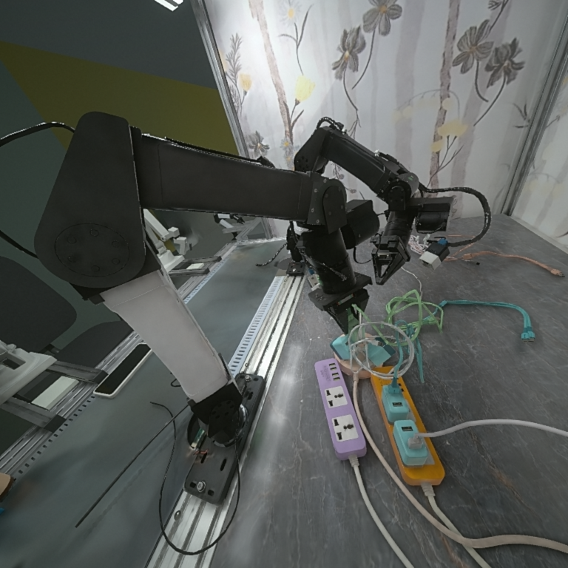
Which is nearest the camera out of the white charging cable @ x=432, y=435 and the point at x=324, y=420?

white charging cable @ x=432, y=435

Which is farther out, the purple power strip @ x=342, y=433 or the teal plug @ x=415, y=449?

purple power strip

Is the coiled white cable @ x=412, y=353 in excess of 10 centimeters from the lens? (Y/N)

Y

